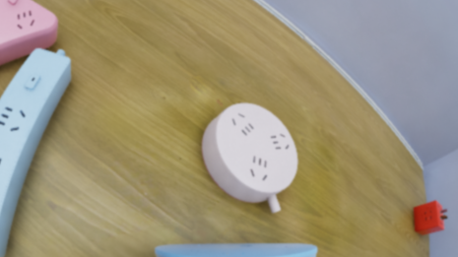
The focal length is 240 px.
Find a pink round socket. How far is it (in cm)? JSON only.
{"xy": [242, 153], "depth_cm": 21.8}
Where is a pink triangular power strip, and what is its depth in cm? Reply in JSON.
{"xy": [17, 31], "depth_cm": 14.1}
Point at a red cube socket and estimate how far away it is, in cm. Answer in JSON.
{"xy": [433, 221], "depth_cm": 36.6}
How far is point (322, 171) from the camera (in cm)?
31.1
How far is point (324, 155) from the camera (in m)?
0.33
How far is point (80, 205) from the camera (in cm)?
15.3
